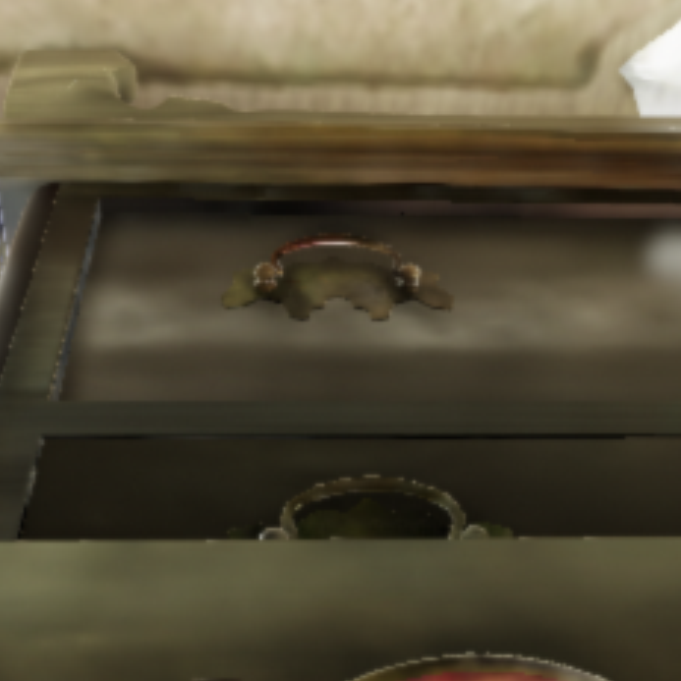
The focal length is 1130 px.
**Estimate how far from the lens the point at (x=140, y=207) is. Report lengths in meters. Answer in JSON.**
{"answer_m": 0.551}

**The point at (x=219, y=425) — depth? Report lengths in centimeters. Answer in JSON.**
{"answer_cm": 40.0}

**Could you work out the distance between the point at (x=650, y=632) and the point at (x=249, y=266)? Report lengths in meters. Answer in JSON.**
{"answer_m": 0.345}

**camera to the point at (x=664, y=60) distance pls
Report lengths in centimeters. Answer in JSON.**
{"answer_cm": 64.0}

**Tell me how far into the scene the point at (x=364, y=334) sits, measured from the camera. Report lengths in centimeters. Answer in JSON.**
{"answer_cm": 46.8}

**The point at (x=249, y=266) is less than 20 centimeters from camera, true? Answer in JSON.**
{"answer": false}

